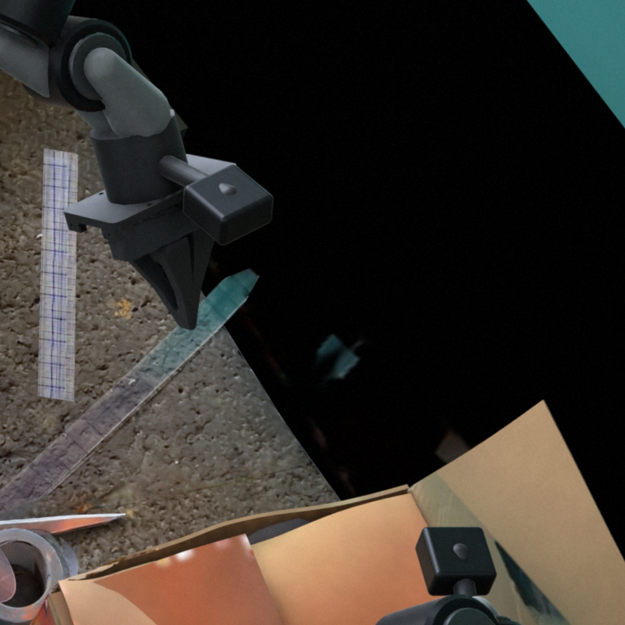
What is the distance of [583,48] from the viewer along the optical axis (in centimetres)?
245.6

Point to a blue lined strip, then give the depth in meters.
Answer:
(59, 271), 1.945 meters

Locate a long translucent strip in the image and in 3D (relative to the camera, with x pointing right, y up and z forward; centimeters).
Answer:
(170, 352), at (-11.2, -3.2, 193.8)

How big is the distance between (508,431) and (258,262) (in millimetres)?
499

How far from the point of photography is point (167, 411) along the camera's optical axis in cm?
191.8

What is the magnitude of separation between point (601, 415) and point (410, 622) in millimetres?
937

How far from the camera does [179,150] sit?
1588mm

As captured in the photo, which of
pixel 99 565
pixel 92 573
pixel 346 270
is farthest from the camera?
pixel 346 270

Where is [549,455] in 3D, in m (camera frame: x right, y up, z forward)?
(0.172, -0.104, 1.792)

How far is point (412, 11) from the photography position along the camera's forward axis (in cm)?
244.5

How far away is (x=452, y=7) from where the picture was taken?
2.462 meters

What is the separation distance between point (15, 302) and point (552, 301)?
24.04 inches

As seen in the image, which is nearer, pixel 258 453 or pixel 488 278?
pixel 258 453

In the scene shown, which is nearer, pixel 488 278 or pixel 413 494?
pixel 413 494

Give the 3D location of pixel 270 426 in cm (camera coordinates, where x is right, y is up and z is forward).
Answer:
(-3.3, -9.0, 193.9)

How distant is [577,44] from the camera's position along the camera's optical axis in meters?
2.461

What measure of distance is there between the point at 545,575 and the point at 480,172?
2.225 ft

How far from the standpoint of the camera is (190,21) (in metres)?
2.357

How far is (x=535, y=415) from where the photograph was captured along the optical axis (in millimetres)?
1800
